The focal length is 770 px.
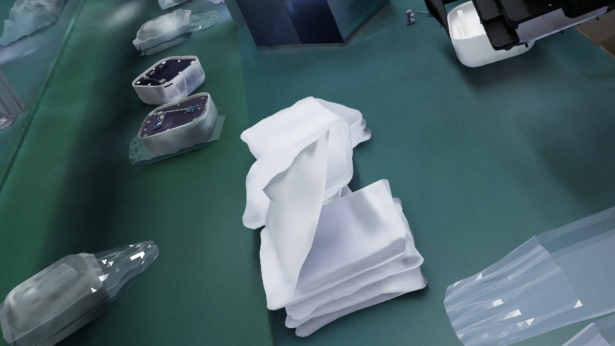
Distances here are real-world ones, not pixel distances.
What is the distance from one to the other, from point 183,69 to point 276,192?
56.2cm

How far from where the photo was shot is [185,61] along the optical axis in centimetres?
124.5

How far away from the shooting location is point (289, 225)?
676mm

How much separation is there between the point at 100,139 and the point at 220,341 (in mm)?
602

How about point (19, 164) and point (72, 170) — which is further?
point (19, 164)

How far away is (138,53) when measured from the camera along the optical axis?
1.503m

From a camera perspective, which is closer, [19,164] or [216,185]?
[216,185]

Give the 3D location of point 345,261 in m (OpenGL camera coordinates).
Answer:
(0.032, -0.074, -0.645)

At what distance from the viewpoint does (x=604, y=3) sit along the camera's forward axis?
57.2 cm

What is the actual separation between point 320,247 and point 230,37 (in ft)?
2.555

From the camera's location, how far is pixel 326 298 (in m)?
0.644

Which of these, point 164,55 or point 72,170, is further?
point 164,55

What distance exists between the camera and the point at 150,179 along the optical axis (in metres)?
1.027

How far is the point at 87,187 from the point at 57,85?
0.527 metres

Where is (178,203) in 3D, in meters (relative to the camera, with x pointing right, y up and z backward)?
(-0.158, -0.037, -0.943)

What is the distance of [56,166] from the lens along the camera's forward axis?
1.188 meters

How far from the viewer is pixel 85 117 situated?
132.1 centimetres
